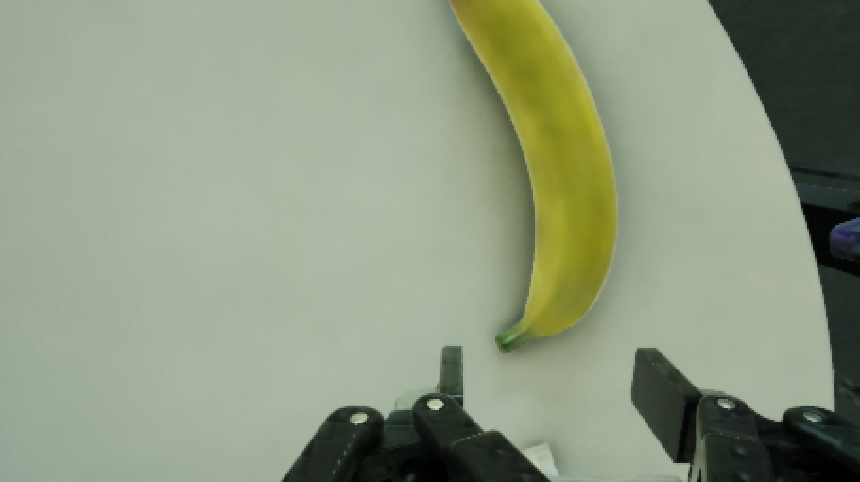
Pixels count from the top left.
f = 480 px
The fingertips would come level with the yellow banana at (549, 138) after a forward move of 0.045 m.
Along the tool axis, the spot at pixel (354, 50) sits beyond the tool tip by 0.083 m.
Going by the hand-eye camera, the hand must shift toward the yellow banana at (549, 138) up.
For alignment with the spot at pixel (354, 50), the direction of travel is left.
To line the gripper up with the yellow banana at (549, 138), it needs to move 0.006 m right.
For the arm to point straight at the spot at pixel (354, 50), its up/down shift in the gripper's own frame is 0.119 m up.
